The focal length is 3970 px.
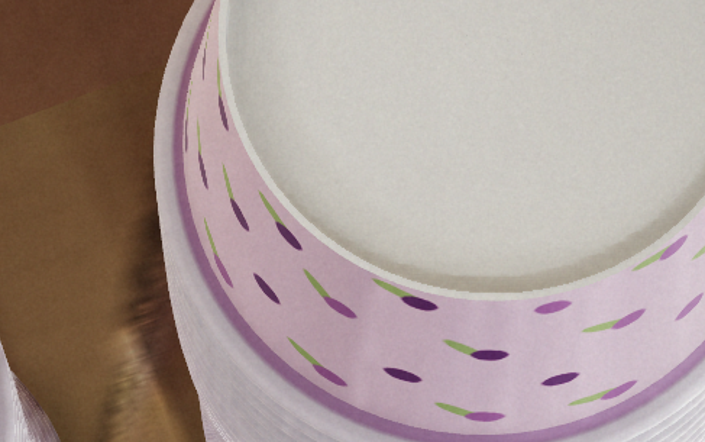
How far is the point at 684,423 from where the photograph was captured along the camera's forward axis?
0.596 m

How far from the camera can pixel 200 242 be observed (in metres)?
0.585

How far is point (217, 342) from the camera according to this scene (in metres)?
0.586

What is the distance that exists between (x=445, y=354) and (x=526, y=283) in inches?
0.83

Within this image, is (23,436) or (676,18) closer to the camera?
(676,18)

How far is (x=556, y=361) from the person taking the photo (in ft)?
1.805

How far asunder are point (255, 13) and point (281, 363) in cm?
6.5

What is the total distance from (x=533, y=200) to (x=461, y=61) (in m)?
0.022

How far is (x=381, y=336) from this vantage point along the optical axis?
21.49 inches

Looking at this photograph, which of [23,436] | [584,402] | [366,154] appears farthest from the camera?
[23,436]

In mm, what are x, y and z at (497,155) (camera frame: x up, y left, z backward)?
(9, -19, -534)

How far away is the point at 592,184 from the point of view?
53.3cm

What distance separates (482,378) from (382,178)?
0.037 meters

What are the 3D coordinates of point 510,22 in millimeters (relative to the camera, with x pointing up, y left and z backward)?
(27, -21, -538)

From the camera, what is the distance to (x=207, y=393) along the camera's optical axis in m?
0.630

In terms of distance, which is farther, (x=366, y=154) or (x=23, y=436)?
(x=23, y=436)

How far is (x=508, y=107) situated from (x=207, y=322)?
72 millimetres

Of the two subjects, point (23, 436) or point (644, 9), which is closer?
point (644, 9)

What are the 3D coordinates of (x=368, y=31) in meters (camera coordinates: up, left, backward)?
(0.026, -0.002, -0.538)

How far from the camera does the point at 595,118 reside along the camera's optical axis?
53.5 centimetres

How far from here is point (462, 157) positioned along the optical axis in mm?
534

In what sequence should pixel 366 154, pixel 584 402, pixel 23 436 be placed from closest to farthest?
pixel 366 154 → pixel 584 402 → pixel 23 436

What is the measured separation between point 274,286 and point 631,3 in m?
0.065
